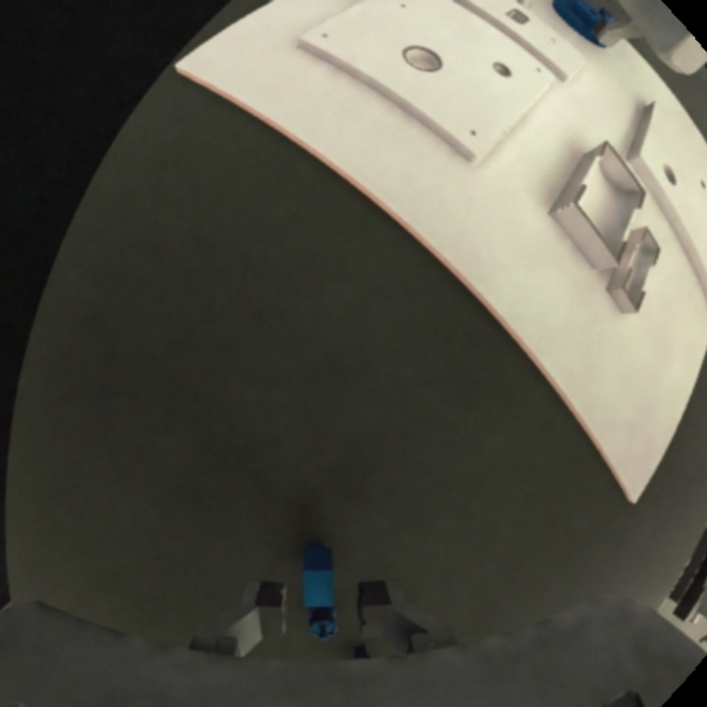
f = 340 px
how far sideways is the white task board seen at (491, 127) from the tool tip
(in cm) Roughly is fine. Tell me briefly. -> 8 cm to the right or so.
Up or down from the gripper's aim in the wrist cam: how far to the small dark-blue cylinder seen at (326, 620) in cm? Roughly is fine. Answer in a sentence. -> I'd say 3 cm down.
Please give the horizontal and the vertical move that line up the jaws with the spot at (133, 257). (in cm) Roughly is fine. Answer in a sentence. -> I'd say 9 cm to the left and 14 cm up.
Should the arm shift up or down, in the image from its camera, to be aimed at the white task board seen at (491, 127)? Answer in a sentence. -> I'd say up.
Need the left-right offset of the spot at (121, 522) wrt the fingertips. (in cm) Roughly is fine. Tell me briefly. -> Close to 10 cm to the left.
how far is the spot at (133, 257) in front of gripper along the direction its pointing
(in cm) Roughly is fine. Tell me briefly. -> Something like 3 cm.
Would the gripper have to move left or right to meet the spot at (444, 466)? Answer in a sentence. -> I'd say right.
